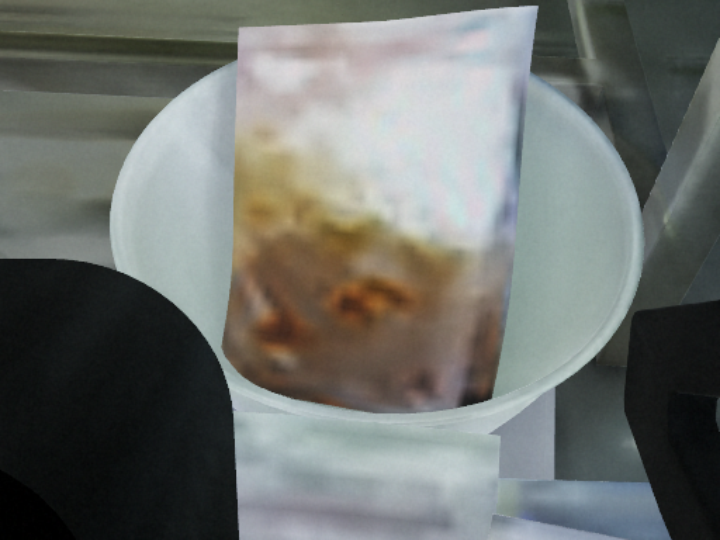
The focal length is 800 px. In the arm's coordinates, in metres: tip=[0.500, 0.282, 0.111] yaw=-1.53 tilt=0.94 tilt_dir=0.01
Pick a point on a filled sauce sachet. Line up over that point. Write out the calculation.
Filled sauce sachet: at (374, 117)
Where the gripper would land: (303, 467)
Gap right in the image ~ 0.012 m
Gap up in the image ~ 0.083 m
Image right, in the arm's axes = (cos(yaw), sin(yaw)) = (cos(-1.53), sin(-1.53)) = (0.041, -0.999)
Image up, in the arm's axes = (-sin(yaw), cos(yaw)) = (0.999, 0.041)
Move = gap right * image right + gap up * image up = 0.012 * (0.041, -0.999) + 0.083 * (0.999, 0.041) = (0.083, -0.009) m
Goal = tip + move = (0.500, 0.282) + (0.083, -0.009) = (0.583, 0.273) m
Length of the move = sqrt(0.083**2 + (-0.009)**2) = 0.083 m
Already lined up (within 0.02 m)? 0.083 >= 0.02, so no
